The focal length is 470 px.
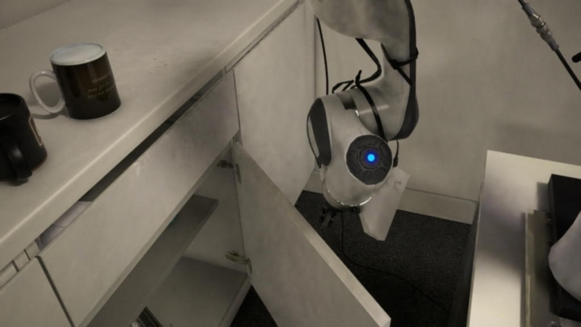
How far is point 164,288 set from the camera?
4.636ft

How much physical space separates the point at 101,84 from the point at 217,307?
81.6cm

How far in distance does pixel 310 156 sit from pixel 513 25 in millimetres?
824

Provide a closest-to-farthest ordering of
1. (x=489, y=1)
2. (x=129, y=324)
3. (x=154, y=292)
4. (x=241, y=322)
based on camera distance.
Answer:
(x=129, y=324), (x=154, y=292), (x=489, y=1), (x=241, y=322)

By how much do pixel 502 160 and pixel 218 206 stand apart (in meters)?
0.75

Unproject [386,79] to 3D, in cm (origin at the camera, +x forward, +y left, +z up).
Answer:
(73.9, -15.1, 13.3)

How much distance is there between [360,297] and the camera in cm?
79.0

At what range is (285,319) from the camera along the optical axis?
4.042 feet

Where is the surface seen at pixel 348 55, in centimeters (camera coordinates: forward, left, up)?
(160.2, -19.7, 36.7)

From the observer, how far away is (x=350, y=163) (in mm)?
667

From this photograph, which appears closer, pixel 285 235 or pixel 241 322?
pixel 285 235

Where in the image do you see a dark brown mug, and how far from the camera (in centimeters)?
[84, 75], 72.4 centimeters

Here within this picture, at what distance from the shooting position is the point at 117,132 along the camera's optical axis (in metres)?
0.74

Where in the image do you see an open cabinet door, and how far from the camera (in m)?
[274, 247], 1.114 m

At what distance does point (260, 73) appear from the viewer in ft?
4.00

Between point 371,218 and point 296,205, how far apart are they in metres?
1.13

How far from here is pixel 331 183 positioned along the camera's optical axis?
76.1cm

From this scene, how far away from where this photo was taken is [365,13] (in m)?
0.57

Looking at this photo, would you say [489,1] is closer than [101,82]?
No
